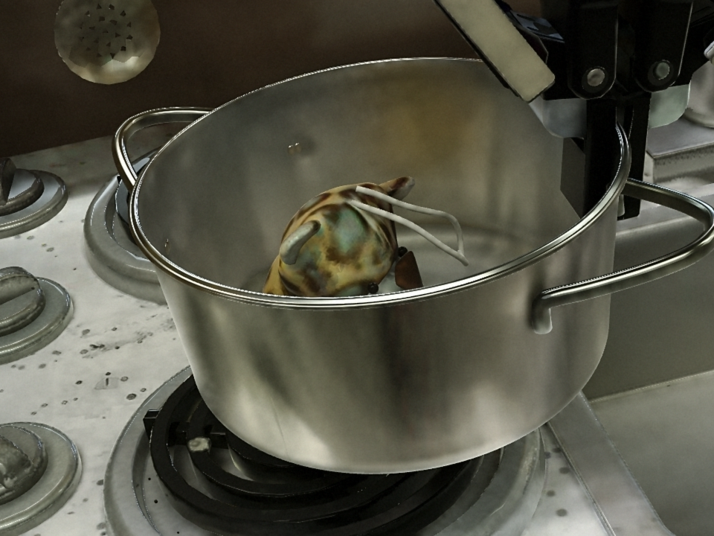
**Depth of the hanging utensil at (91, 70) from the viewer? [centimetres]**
54.4 centimetres

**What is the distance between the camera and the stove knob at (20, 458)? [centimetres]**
40.5 centimetres

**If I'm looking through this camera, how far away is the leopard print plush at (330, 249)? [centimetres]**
32.5 centimetres

